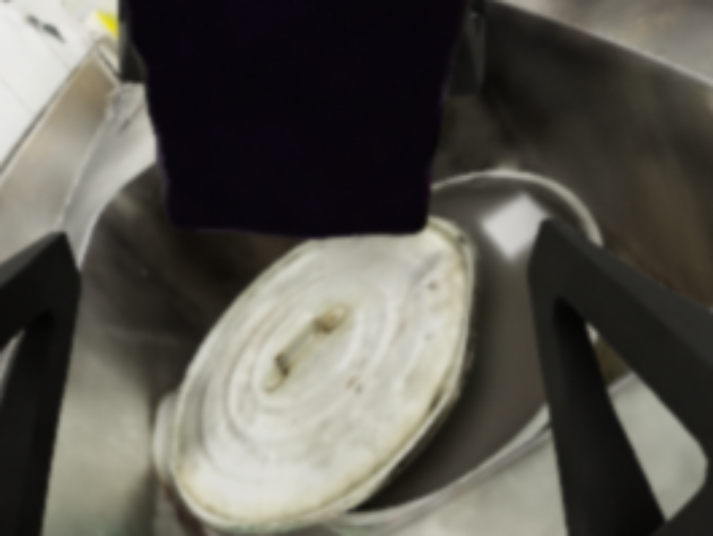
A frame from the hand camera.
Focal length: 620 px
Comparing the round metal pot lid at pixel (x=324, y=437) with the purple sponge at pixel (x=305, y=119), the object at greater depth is the round metal pot lid.
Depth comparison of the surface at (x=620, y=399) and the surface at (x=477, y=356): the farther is the surface at (x=477, y=356).
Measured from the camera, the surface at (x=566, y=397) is 4 inches away.
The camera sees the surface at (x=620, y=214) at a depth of 23 inches.
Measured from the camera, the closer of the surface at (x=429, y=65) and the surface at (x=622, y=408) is the surface at (x=429, y=65).
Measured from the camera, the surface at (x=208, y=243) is 33 inches away.
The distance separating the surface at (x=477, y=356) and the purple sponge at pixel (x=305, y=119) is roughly 15 inches.
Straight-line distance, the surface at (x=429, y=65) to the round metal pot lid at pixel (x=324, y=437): 17 inches.
